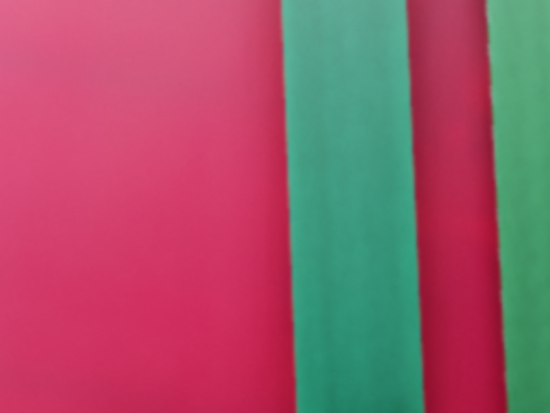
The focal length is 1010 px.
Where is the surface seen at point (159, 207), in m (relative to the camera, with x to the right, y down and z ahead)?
(-0.015, 0.000, 0.132)

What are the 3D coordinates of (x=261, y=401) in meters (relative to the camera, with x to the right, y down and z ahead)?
(-0.001, 0.025, 0.133)

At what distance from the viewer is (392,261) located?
125mm

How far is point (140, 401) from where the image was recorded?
0.134 metres

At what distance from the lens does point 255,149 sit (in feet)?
0.430

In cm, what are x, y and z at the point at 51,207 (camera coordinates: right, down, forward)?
(-2.9, 0.0, 13.3)

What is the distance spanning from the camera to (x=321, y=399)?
12.6cm

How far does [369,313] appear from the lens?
125mm

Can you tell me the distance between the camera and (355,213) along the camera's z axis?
125mm

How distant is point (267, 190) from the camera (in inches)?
5.16

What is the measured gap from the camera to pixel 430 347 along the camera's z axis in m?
0.131

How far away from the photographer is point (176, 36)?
0.131 meters
